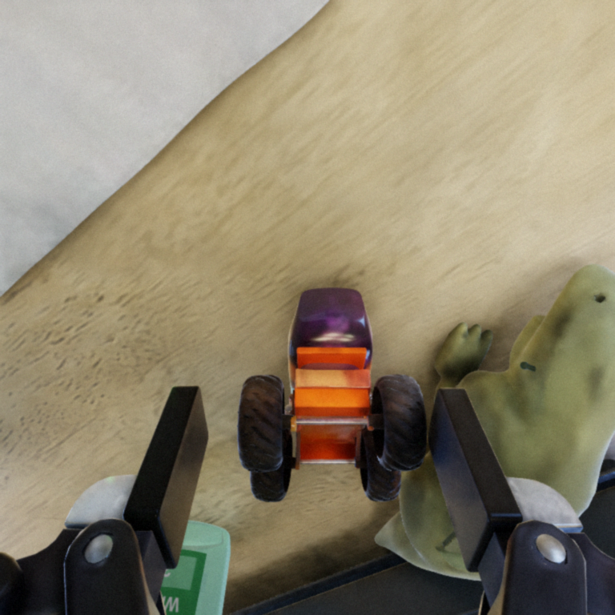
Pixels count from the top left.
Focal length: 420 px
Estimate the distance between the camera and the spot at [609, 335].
roughly 114 mm

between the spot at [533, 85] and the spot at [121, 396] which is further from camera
the spot at [121, 396]

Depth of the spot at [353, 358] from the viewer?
roughly 126 mm

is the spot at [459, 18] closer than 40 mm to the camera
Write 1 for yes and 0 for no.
0

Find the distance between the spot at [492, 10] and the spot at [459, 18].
roughly 8 mm

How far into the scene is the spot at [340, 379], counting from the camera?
roughly 129 mm

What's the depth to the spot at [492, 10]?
roughly 105 mm

